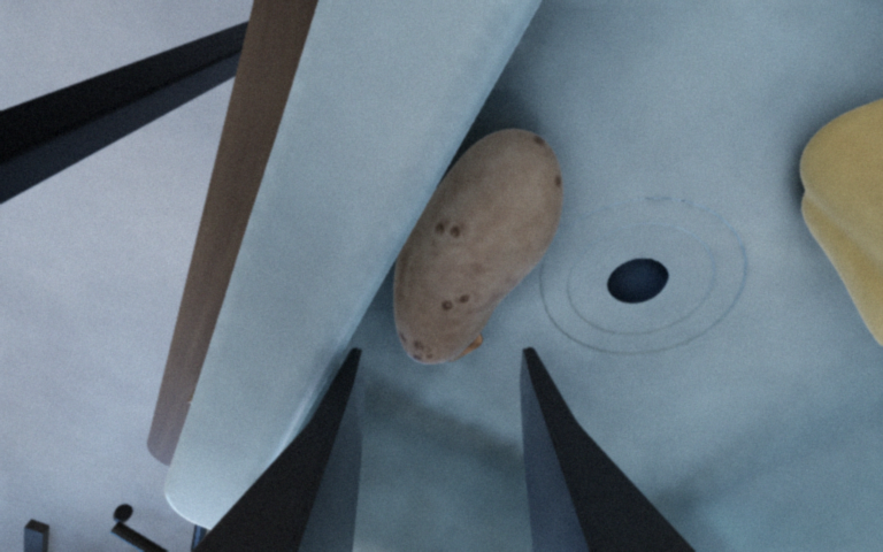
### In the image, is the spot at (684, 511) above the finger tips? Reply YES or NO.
NO

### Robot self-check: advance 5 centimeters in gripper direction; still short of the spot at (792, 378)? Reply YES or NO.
NO

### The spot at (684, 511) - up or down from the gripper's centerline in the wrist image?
Down

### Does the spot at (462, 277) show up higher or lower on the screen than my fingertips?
Higher

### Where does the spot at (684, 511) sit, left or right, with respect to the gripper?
Right

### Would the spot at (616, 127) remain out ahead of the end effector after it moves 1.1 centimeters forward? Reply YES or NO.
YES

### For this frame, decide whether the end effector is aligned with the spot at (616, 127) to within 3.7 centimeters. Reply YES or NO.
NO

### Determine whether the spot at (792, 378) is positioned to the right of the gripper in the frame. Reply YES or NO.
YES

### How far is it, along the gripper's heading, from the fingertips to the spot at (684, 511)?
3.5 centimeters

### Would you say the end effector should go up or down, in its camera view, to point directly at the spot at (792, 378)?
Down

